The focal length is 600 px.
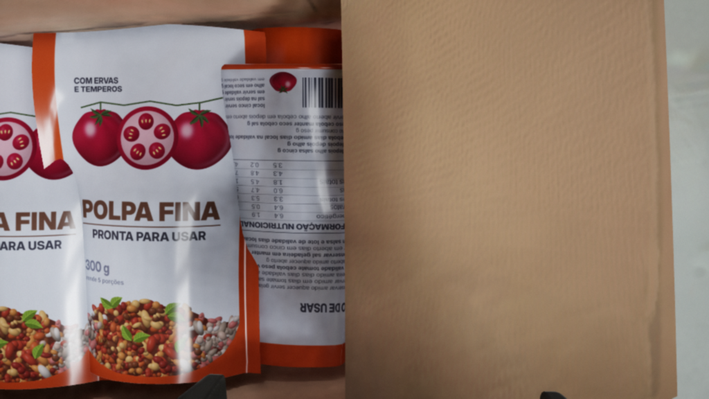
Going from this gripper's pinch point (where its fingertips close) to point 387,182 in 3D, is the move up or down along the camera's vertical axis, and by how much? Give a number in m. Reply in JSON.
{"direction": "up", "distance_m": 0.044}

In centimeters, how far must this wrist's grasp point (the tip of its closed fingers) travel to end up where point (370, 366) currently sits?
10.9

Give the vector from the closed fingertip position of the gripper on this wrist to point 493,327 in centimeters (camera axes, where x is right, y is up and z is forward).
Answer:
(4.4, -0.7, 10.2)

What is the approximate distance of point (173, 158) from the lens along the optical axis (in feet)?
0.950

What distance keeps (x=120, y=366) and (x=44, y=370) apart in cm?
4.0

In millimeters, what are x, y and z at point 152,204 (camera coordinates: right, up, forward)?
(-97, -2, 287)

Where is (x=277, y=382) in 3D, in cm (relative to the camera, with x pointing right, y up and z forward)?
(-4.1, -9.8, 31.9)

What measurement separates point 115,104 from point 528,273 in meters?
0.210

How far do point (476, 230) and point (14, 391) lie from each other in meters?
0.278

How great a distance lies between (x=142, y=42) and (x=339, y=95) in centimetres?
10.1

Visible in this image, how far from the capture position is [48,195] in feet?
0.962

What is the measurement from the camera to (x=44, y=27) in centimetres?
27.6

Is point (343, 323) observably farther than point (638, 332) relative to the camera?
Yes

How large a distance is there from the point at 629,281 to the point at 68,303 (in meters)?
0.255

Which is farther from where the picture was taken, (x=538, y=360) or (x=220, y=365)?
(x=220, y=365)

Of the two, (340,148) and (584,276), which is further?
(340,148)

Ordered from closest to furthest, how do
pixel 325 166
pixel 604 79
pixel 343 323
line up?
pixel 604 79 → pixel 325 166 → pixel 343 323

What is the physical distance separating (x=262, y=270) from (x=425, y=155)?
13.4 cm

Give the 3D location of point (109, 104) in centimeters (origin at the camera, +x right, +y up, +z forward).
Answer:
(-12.0, 4.6, 29.2)

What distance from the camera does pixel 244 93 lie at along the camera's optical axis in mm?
286

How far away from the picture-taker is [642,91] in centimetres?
19.2

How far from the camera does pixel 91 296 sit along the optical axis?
0.298 meters

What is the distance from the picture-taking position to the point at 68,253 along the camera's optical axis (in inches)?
11.64

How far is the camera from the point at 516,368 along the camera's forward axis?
8.30 inches

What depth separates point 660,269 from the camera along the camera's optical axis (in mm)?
202

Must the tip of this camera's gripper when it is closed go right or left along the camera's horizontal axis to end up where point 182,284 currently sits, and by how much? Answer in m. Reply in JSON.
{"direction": "left", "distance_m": 0.088}

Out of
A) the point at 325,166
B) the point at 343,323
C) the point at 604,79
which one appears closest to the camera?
the point at 604,79
